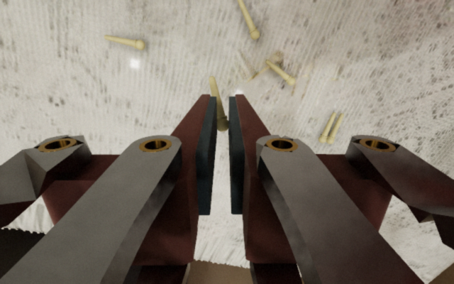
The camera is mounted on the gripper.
Measured from the camera, the cream bridge pin @ (137, 44) is 16.5 centimetres away.
To line up with the cream bridge pin @ (137, 44), the gripper must shift left.
